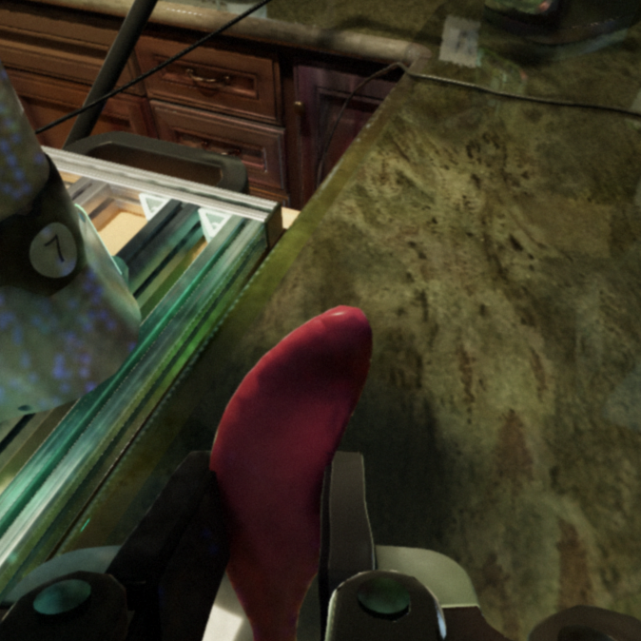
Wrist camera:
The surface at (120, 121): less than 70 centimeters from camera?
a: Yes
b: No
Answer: b: No
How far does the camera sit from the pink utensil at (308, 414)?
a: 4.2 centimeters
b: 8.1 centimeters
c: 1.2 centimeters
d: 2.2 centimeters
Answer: b: 8.1 centimeters
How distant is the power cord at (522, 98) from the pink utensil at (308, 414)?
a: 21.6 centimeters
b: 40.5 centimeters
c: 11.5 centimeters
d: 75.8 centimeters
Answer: d: 75.8 centimeters
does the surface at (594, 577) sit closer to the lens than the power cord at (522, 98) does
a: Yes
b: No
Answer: a: Yes
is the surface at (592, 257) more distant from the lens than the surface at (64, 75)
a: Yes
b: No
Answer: b: No
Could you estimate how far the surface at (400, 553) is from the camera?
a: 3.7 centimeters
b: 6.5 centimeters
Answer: b: 6.5 centimeters
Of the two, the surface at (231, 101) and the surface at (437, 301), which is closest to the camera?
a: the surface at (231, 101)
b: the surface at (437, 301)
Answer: b: the surface at (437, 301)
